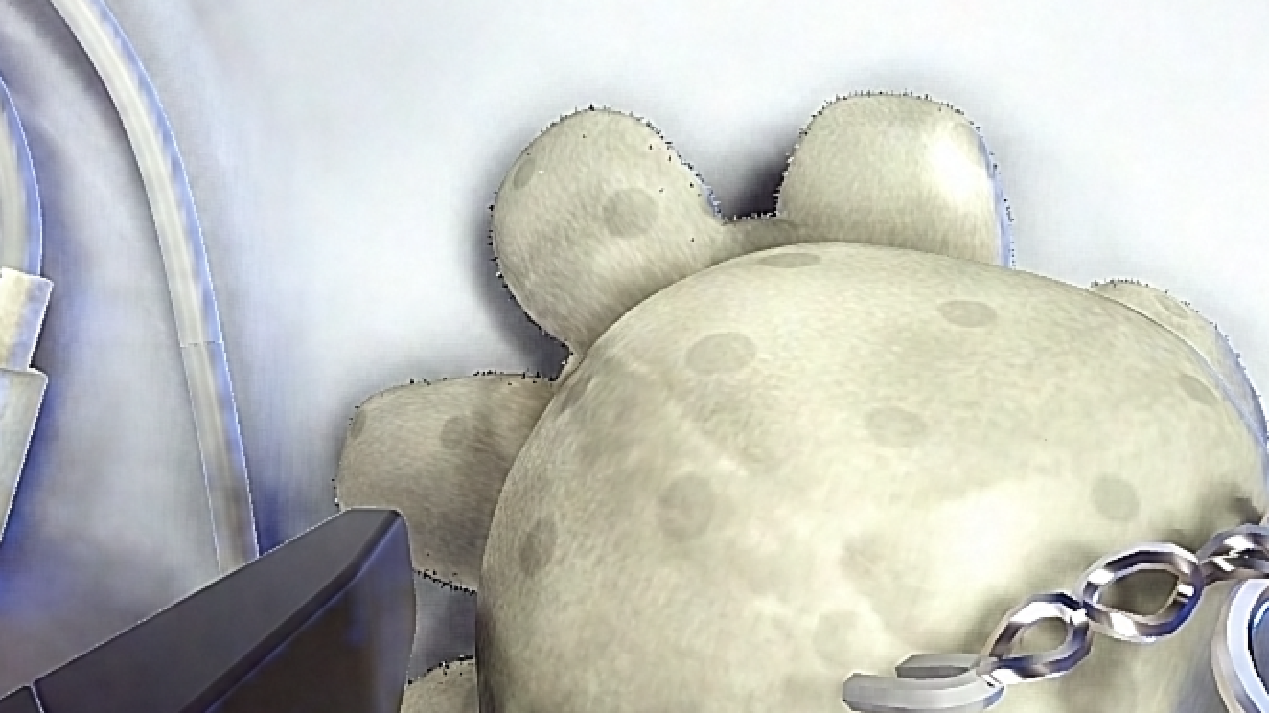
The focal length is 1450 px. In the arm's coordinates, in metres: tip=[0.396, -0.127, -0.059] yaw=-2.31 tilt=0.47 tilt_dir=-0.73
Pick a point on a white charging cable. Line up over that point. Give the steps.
White charging cable: pixel (140, 115)
Spot straight below the gripper: (865, 567)
Gap right in the picture ≈ -0.068 m
Gap up in the picture ≈ 0.040 m
Picture right, in the arm's axes = (cos(yaw), sin(yaw)) = (cos(-2.31), sin(-2.31)) = (-0.674, -0.739)
Picture up, in the arm's axes = (-sin(yaw), cos(yaw)) = (0.739, -0.674)
Move = gap right × picture right + gap up × picture up = -0.068 × (-0.674, -0.739) + 0.040 × (0.739, -0.674) = (0.075, 0.023) m
New position = tip + move = (0.396, -0.127) + (0.075, 0.023) = (0.471, -0.104) m
Length of the move = √(0.075² + 0.023²) = 0.078 m
Lined up to begin with (within 0.02 m)? 0.078 ≥ 0.02, so no
